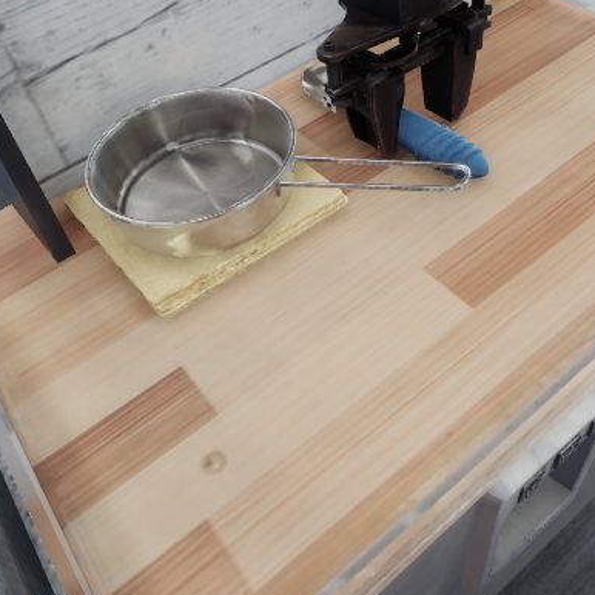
> I'd like the distance from the camera to the silver metal vessel at pixel (225, 190).
approx. 31.7 cm
> I'm wondering how far pixel (102, 194) is from the silver metal vessel at pixel (225, 190).
approx. 5.9 cm
> At what distance from the camera does the yellow folded cloth at pixel (181, 278) appear?
approx. 28.6 cm
> In this picture, how far from the camera is pixel (356, 130)?
approx. 32.0 cm
> Is pixel (207, 224) farther from the camera than pixel (262, 179), or is it the other way around?
pixel (262, 179)
> At what distance from the camera does pixel (161, 184) appear?
approx. 32.8 cm
> What is the depth value of pixel (102, 194)?
approx. 30.3 cm
